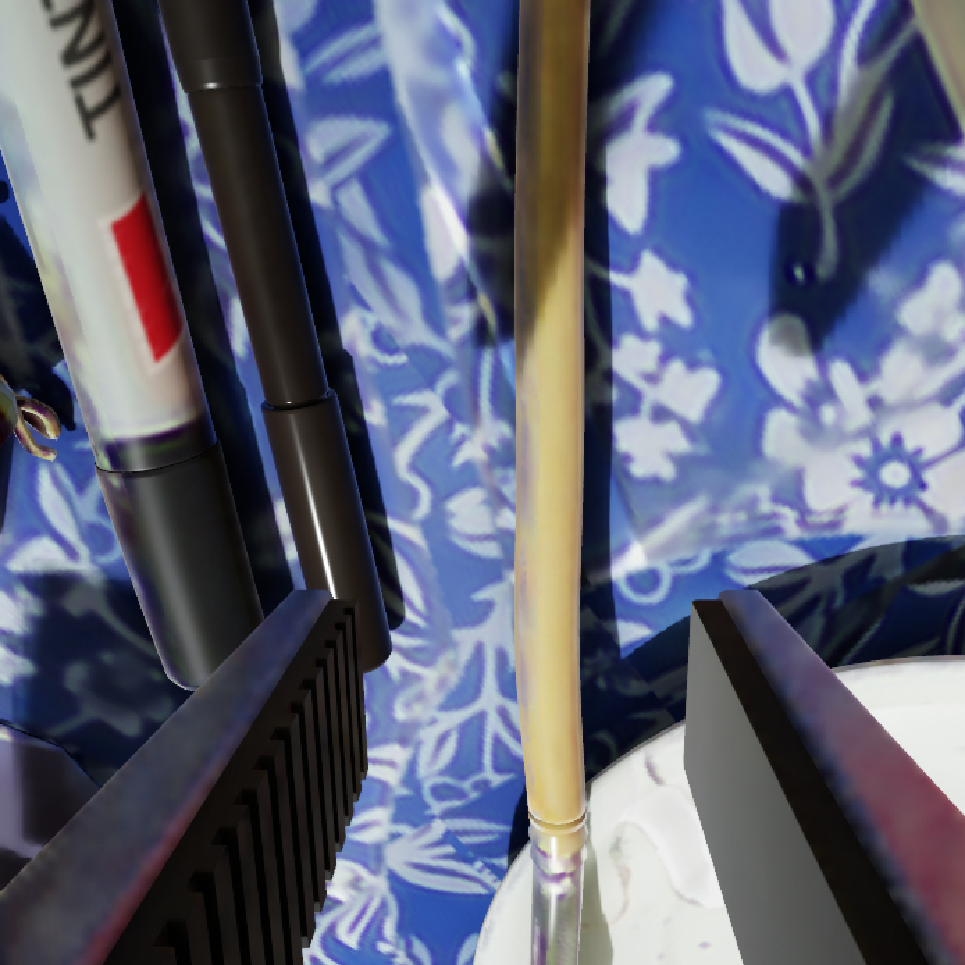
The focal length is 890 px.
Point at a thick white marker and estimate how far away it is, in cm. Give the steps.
Pixel: (148, 398)
Endpoints: (64, 353), (187, 323)
Apparent size = √((187 - 64)² + (353 - 323)²) = 127 px
True size ≈ 1.7 cm
Distance from the camera = focal length · true size / apparent size = 890 · 1.7 / 127 = 11.9 cm
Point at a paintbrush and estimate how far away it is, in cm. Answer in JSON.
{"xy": [558, 643], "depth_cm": 13.5}
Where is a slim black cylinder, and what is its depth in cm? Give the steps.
Pixel: (346, 573)
Endpoints: (294, 542), (366, 524)
Apparent size = √((366 - 294)² + (542 - 524)²) = 74 px
True size ≈ 1.2 cm
Distance from the camera = focal length · true size / apparent size = 890 · 1.2 / 74 = 14.4 cm
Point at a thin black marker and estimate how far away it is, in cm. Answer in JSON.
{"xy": [267, 241], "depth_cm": 12.3}
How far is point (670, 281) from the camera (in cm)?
13.5
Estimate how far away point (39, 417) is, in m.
0.141
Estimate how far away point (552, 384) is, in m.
0.123
